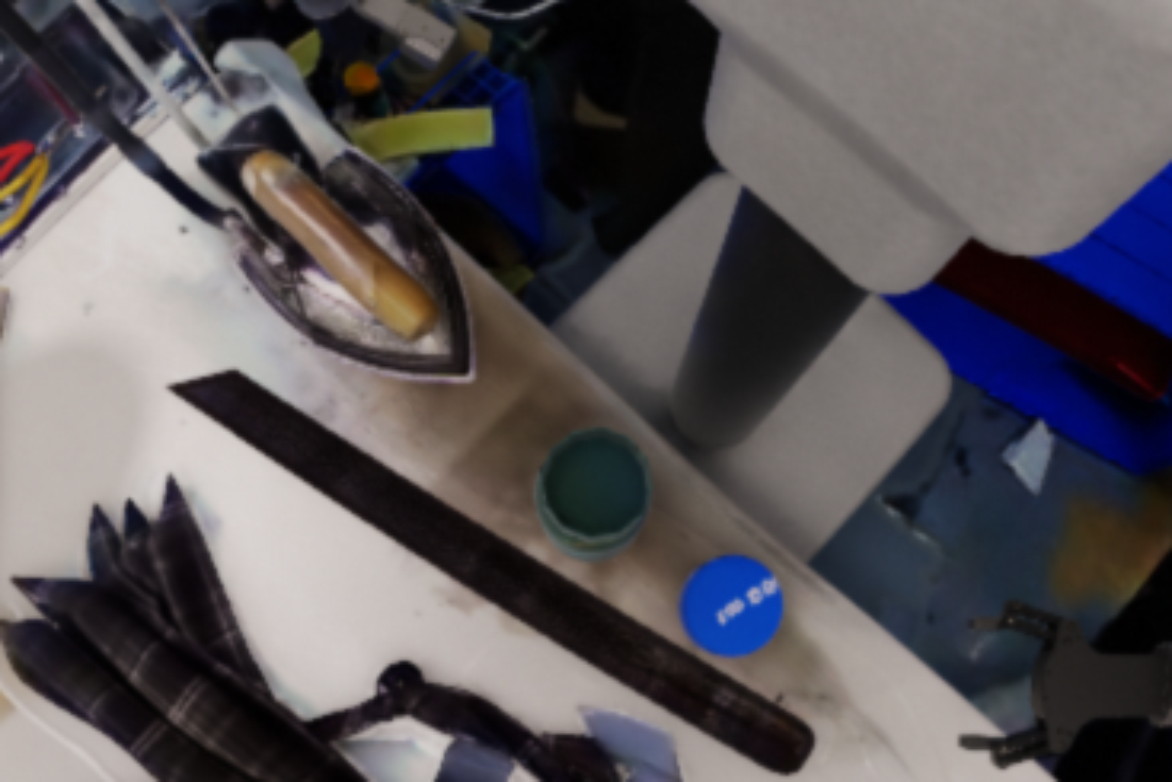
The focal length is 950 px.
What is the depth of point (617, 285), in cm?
129.8
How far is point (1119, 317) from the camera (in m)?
1.382
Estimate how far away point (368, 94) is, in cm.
103.1
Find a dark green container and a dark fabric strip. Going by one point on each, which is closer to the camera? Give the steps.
Dark green container: at (595, 502), depth ≈ 57.9 cm
Dark fabric strip: at (301, 448), depth ≈ 73.5 cm
Depths: 57.9 < 73.5
Closer: dark green container
